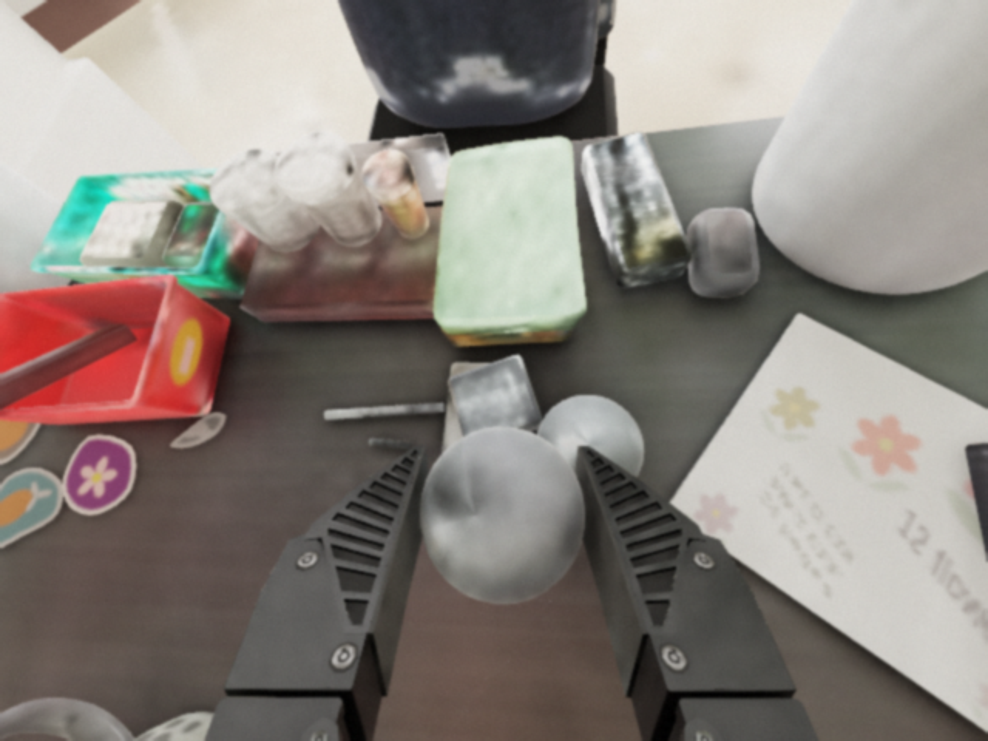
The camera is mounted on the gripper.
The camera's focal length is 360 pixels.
Gripper tips nearest to the glossy rectangular block at column 641, row 236 or the round sticker at column 40, row 496?
the glossy rectangular block
from the fingertips, is the white printed card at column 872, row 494 under 38 cm away
yes
Please estimate how far the pale green block at column 517, row 258 lies ahead of the gripper tips along its pointing axis. No need to be exact.
~12 cm
vertical offset of the pale green block at column 517, row 258 from the tool axis in the gripper's frame? No need to be exact.
up 6 cm
